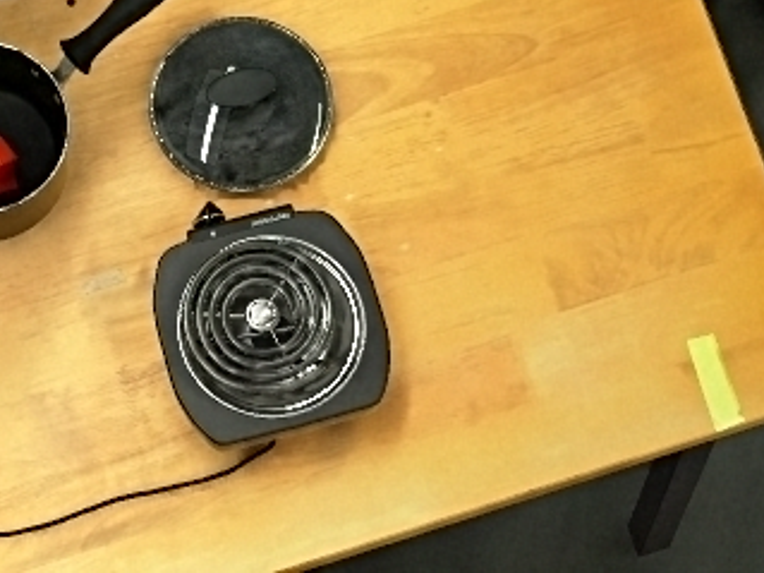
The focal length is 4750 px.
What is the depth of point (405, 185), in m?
4.361
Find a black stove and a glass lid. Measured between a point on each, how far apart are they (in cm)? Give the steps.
Black stove: pixel (279, 360), depth ≈ 421.9 cm
Glass lid: pixel (209, 121), depth ≈ 435.3 cm
Difference in the image plane ≈ 21.8 cm
Depth difference = 435.3 - 421.9 = 13.4 cm
Total distance = sqrt(difference in the image plane^2 + depth difference^2) = sqrt(21.8^2 + 13.4^2) = 25.6 cm
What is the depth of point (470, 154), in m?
4.371
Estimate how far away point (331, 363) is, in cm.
422.4
